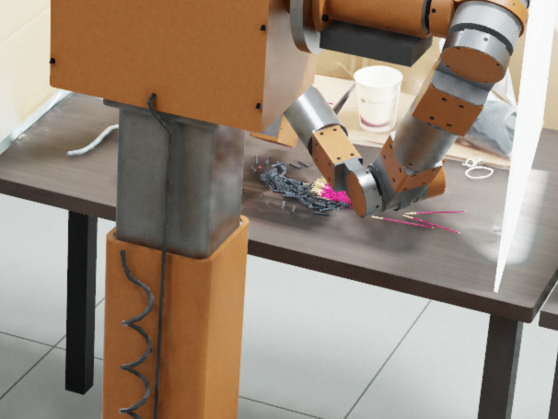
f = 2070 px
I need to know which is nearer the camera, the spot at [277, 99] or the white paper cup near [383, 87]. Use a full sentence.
Out of the spot at [277, 99] and the white paper cup near [383, 87], closest to the camera is the spot at [277, 99].
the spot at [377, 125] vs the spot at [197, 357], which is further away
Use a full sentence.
Between the spot at [377, 125] and the spot at [197, 357], the more distant from the lens is the spot at [377, 125].
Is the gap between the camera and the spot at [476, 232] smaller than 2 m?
No
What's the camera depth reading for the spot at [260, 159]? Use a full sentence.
Along the camera's viewing axis, the spot at [260, 159] is 3.13 m out.
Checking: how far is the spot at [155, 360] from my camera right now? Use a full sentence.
The distance between the lens and the spot at [155, 360] is 2.55 m.
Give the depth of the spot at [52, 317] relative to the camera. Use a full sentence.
Relative to the camera, the spot at [52, 317] sits at a depth of 4.14 m.
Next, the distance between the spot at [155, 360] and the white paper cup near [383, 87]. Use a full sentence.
distance from the spot at [155, 360] to the white paper cup near [383, 87] is roughly 0.80 m
